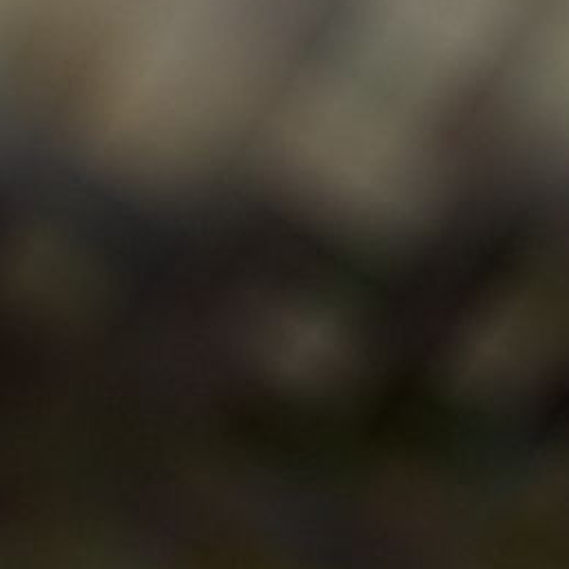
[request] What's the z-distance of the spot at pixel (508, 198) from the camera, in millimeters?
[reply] 30 mm
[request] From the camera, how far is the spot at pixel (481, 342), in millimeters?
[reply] 31 mm
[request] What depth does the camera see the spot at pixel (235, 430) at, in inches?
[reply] 1.2 in
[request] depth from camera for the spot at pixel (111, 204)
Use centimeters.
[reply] 2.9 cm
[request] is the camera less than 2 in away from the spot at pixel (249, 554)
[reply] yep
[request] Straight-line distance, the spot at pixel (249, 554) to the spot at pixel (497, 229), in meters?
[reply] 0.009 m
